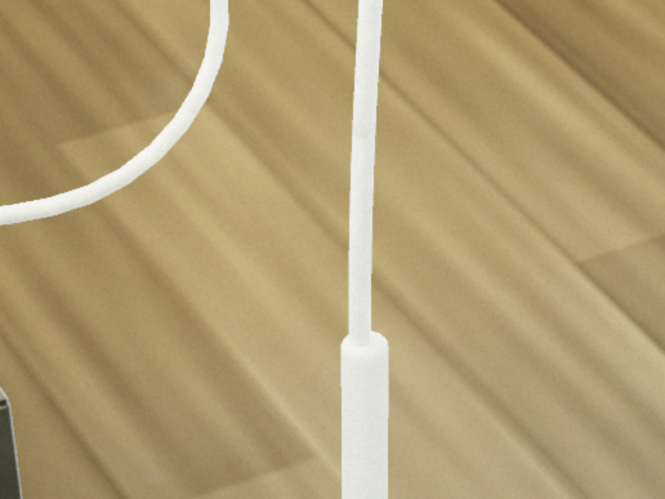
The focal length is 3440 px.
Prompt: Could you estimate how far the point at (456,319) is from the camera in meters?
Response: 2.27 m

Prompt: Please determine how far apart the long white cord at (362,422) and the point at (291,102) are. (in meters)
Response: 1.73 m

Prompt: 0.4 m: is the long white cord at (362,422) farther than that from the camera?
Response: Yes

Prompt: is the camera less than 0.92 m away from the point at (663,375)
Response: No

